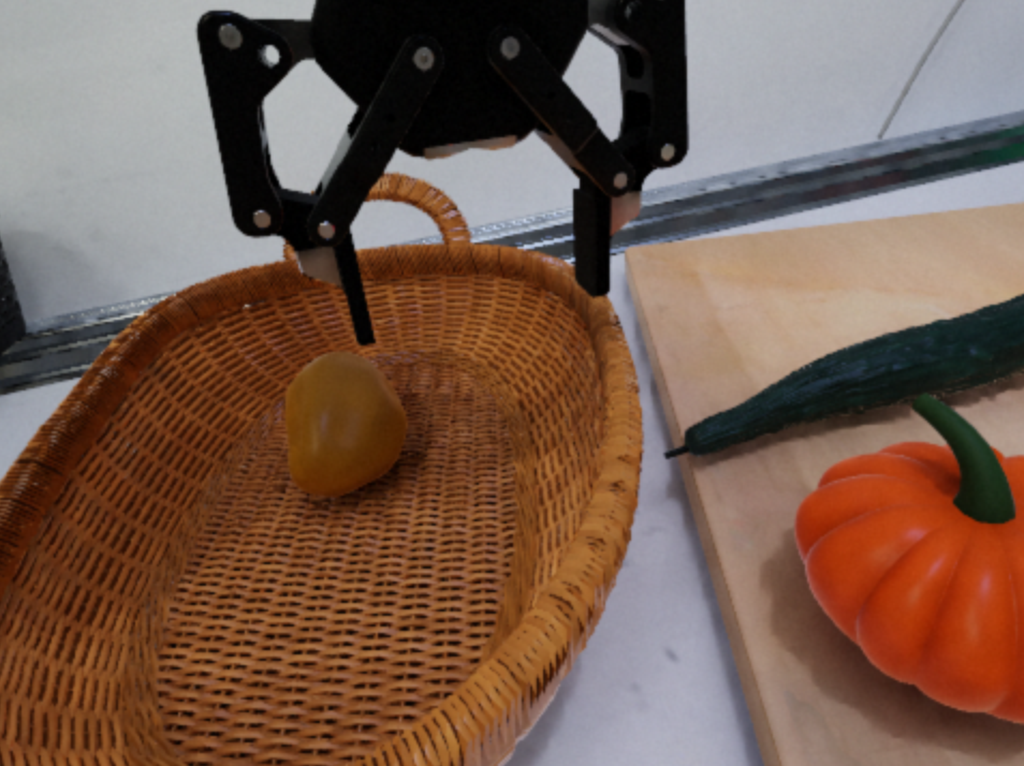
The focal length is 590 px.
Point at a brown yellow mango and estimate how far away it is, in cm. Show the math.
Position in the image: (357, 406)
Endpoints: (285, 424), (407, 424)
Span in the image = 407 − 285 = 122 px
Physical span ≈ 6.2 cm
Depth = focal length × physical span ÷ span in the image = 590 × 6.2 ÷ 122 = 30.0 cm
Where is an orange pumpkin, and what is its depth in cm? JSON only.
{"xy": [1005, 636], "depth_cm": 14.0}
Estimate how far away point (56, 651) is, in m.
0.230
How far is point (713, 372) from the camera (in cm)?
32.6
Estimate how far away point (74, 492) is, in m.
0.270
